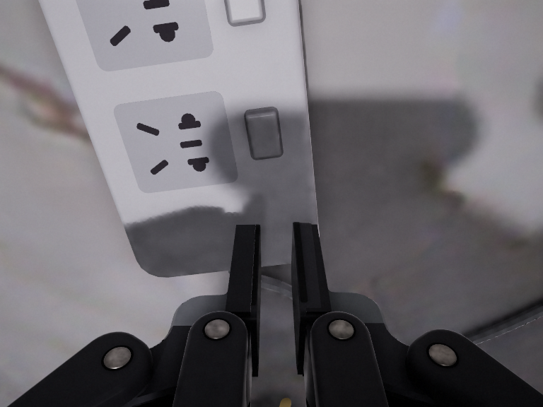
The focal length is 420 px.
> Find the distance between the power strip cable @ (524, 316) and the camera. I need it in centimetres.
~21.6 cm
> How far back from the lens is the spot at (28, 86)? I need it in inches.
~6.2 in
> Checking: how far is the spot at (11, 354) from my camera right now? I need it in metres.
~0.231 m
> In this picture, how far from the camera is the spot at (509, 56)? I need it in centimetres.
~15.4 cm
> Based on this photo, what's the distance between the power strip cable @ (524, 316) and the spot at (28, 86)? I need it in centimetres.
~25.2 cm
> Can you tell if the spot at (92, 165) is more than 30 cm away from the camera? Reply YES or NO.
NO
